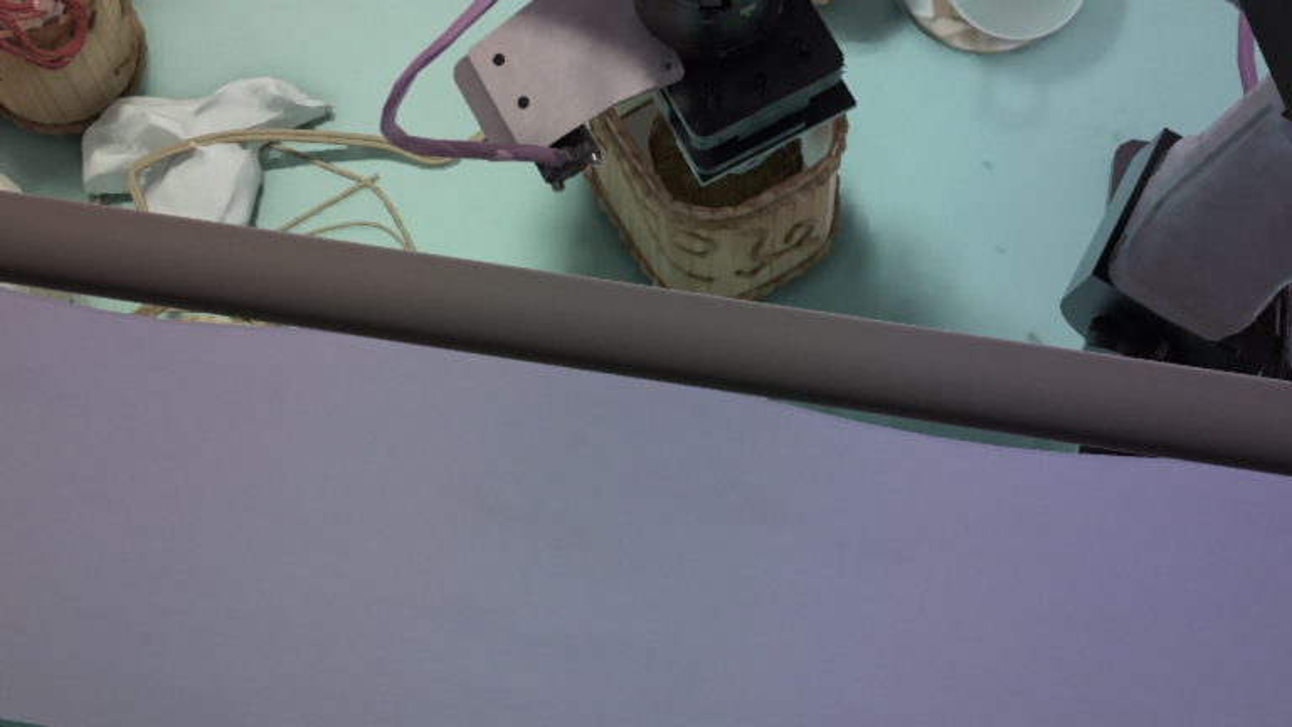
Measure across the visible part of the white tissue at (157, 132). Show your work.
Real size ≈ 9.7 cm
Edges: (82, 162), (287, 81)
Apparent size = √((287 − 82)² + (162 − 81)²) = 220 px
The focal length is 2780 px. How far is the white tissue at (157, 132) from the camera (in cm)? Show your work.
Distance from the camera = focal length × real size ÷ apparent size = 2780 × 9.7 ÷ 220 = 122.6 cm
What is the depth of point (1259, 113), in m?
0.891
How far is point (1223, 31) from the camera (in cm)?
125.8
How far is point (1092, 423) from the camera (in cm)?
52.3
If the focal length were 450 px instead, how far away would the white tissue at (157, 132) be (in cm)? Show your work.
Distance from the camera = focal length × real size ÷ apparent size = 450 × 9.7 ÷ 220 = 19.8 cm
